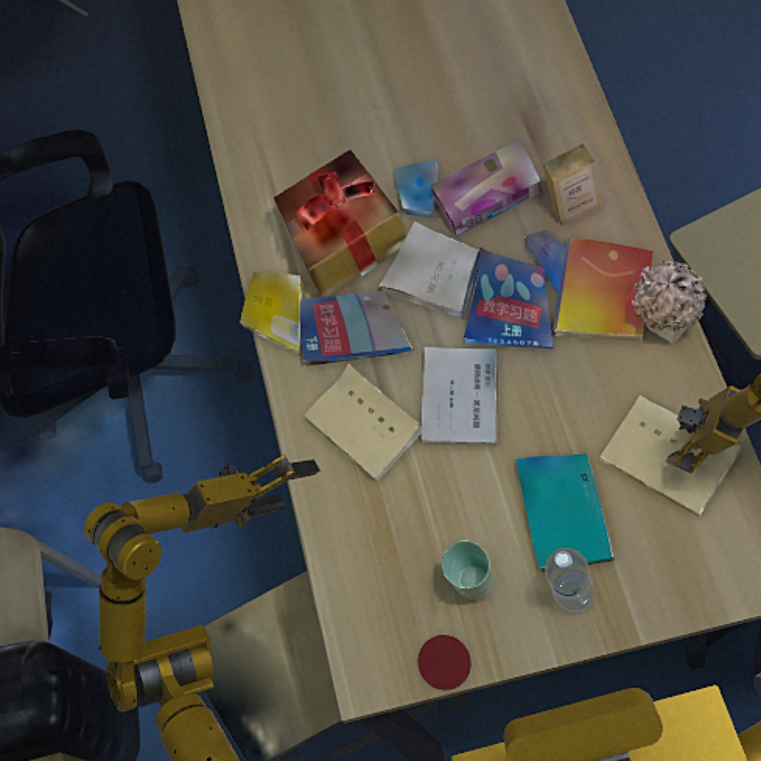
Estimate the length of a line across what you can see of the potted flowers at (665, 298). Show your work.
Physical size ≈ 12.0 cm
Edges: (642, 319), (695, 274)
Size in pixels = sqrt((695 - 642)^2 + (319 - 274)^2) = 70 px
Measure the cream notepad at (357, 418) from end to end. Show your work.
Physical size ≈ 19.6 cm
Edges: (326, 392), (401, 455)
Size in pixels = sqrt((401 - 326)^2 + (455 - 392)^2) = 98 px
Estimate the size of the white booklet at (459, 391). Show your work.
Physical size ≈ 19.0 cm
Edges: (459, 348), (459, 444)
Size in pixels = 444 - 348 = 96 px
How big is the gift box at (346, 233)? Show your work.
Physical size ≈ 23.3 cm
Edges: (308, 174), (370, 270)
Size in pixels = sqrt((370 - 308)^2 + (270 - 174)^2) = 114 px
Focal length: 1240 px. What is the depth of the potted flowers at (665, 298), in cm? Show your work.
Depth = focal length * physical size / size in pixels = 1240 * 12.0 / 70 = 212.6 cm
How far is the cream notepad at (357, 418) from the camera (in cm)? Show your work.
Depth = focal length * physical size / size in pixels = 1240 * 19.6 / 98 = 248.0 cm
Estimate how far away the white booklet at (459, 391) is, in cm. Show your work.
Depth = focal length * physical size / size in pixels = 1240 * 19.0 / 96 = 245.4 cm
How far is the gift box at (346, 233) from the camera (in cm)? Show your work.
Depth = focal length * physical size / size in pixels = 1240 * 23.3 / 114 = 253.4 cm
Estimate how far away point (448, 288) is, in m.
2.436
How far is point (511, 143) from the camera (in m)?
2.504
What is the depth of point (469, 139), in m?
2.615
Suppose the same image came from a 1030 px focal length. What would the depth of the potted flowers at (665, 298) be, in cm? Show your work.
Depth = focal length * physical size / size in pixels = 1030 * 12.0 / 70 = 176.6 cm
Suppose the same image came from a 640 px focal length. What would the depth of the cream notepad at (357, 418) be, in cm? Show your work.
Depth = focal length * physical size / size in pixels = 640 * 19.6 / 98 = 128.0 cm
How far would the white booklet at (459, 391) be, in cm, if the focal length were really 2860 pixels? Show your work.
Depth = focal length * physical size / size in pixels = 2860 * 19.0 / 96 = 566.0 cm
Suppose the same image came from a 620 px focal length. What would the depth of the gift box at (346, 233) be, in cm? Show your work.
Depth = focal length * physical size / size in pixels = 620 * 23.3 / 114 = 126.7 cm
